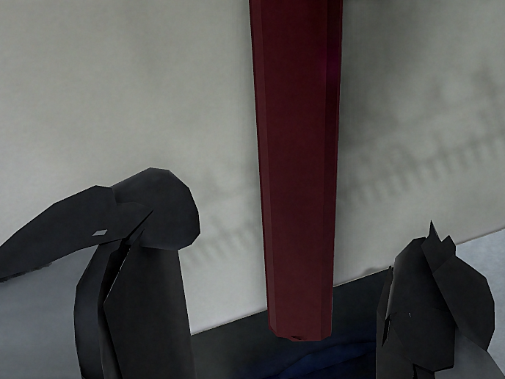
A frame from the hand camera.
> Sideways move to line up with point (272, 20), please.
left 0.3 centimeters
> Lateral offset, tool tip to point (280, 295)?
left 0.4 centimeters
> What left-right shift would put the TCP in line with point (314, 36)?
right 0.4 centimeters
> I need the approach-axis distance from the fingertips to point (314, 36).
1.7 centimeters
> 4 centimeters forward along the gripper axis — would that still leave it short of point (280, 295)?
no
